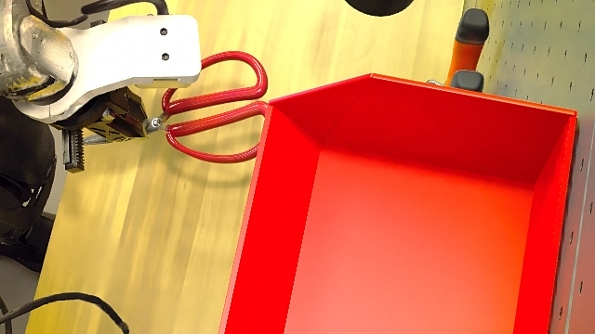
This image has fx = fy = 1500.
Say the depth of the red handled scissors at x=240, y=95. 117.6cm
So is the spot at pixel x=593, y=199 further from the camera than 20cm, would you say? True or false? true
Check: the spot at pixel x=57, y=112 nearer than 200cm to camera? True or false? true
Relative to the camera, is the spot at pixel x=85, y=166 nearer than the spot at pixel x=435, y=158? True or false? false
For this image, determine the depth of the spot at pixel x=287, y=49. 128.0cm
